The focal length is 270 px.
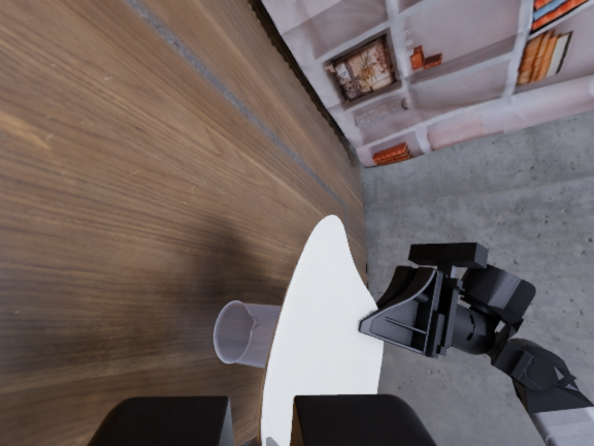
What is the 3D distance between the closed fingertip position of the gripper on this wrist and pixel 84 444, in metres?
0.160

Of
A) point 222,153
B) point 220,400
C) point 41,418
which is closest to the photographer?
point 220,400

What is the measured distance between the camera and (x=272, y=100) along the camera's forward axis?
0.512 metres

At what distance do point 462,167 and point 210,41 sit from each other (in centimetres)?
91.4

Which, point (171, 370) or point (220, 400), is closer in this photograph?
point (220, 400)

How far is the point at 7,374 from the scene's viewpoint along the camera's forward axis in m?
0.146

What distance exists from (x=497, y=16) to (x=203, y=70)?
557mm

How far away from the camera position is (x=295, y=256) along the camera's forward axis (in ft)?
1.705

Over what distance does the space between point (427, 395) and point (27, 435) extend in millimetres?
948

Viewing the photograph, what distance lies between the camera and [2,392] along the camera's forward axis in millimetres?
143

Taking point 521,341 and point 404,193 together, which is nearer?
point 521,341

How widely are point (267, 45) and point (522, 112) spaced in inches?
27.24

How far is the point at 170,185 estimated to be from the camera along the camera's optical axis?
27.5 centimetres

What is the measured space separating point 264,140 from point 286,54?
0.269 meters

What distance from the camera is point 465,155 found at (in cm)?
98.7

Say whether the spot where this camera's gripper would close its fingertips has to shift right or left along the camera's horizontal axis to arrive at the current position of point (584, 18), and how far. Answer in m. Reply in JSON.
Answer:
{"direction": "right", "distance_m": 0.521}

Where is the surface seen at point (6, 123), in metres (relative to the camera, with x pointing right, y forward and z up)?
(-0.200, 0.158, 0.069)

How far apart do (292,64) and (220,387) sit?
0.651 metres

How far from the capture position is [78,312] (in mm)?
185

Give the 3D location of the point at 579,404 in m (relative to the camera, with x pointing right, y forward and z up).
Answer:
(0.289, 0.319, -0.189)

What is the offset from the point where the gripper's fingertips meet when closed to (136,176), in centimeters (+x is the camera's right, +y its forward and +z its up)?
(-14.0, 11.1, 15.5)

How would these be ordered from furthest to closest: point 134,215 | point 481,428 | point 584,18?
point 481,428
point 584,18
point 134,215

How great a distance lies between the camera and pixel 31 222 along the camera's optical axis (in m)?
0.165

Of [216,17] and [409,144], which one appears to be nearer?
[216,17]

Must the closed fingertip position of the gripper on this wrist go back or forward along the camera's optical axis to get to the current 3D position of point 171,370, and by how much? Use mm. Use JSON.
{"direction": "forward", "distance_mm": 122}

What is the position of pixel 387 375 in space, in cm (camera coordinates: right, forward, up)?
(27.3, 89.0, -48.1)

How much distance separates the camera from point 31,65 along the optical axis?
0.570ft
